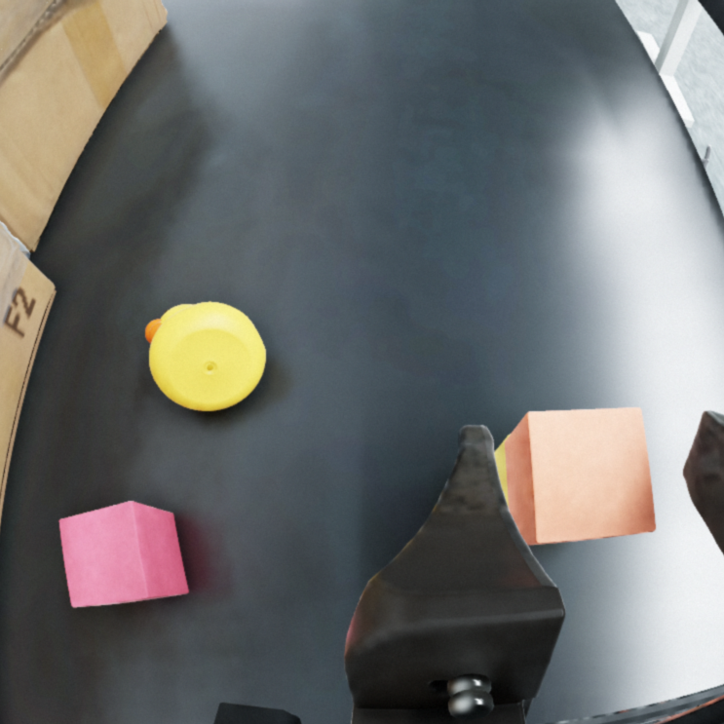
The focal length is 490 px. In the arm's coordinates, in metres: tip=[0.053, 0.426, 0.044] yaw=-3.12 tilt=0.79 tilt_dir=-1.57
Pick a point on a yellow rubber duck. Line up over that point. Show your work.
Yellow rubber duck: pixel (219, 352)
Spot straight below the gripper: (590, 450)
Gap right in the picture ≈ -0.120 m
Gap up in the picture ≈ 0.050 m
Picture right, in the arm's axes = (cos(yaw), sin(yaw)) = (cos(-3.12), sin(-3.12)) = (-1.000, -0.022)
Picture up, in the arm's axes = (-sin(yaw), cos(yaw)) = (0.022, -1.000)
Move = gap right × picture right + gap up × picture up = -0.120 × (-1.000, -0.022) + 0.050 × (0.022, -1.000) = (0.121, -0.047) m
New position = tip + move = (0.053, 0.426) + (0.121, -0.047) = (0.174, 0.379) m
Distance to move = √(0.121² + (-0.047)²) = 0.130 m
Lined up to begin with (within 0.02 m)? 0.130 ≥ 0.02, so no
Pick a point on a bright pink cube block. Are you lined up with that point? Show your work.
Bright pink cube block: pixel (96, 544)
Spot straight below the gripper: (590, 450)
Gap right in the picture ≈ -0.162 m
Gap up in the picture ≈ -0.027 m
Picture right, in the arm's axes = (cos(yaw), sin(yaw)) = (cos(-3.12), sin(-3.12)) = (-1.000, -0.022)
Picture up, in the arm's axes = (-sin(yaw), cos(yaw)) = (0.022, -1.000)
Move = gap right × picture right + gap up × picture up = -0.162 × (-1.000, -0.022) + (-0.027) × (0.022, -1.000) = (0.161, 0.031) m
New position = tip + move = (0.053, 0.426) + (0.161, 0.031) = (0.214, 0.457) m
Distance to move = √(0.161² + 0.031²) = 0.164 m
Lined up (within 0.02 m)? 0.164 ≥ 0.02, so no
